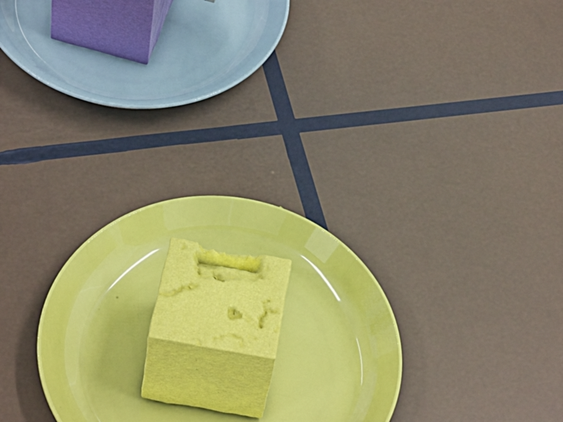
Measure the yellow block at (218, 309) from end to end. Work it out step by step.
Actual size ≈ 7.9 cm
Endpoints: (200, 407), (229, 254)
Size in the image = √((229 - 200)² + (407 - 254)²) = 156 px
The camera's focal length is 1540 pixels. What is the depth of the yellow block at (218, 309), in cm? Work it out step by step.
Depth = focal length × actual size / size in the image = 1540 × 7.9 / 156 = 78.0 cm
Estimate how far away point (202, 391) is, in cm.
76.2
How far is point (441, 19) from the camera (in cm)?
96.0
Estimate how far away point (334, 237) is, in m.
0.826
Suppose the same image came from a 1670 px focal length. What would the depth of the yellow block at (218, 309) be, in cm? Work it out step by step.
Depth = focal length × actual size / size in the image = 1670 × 7.9 / 156 = 84.6 cm
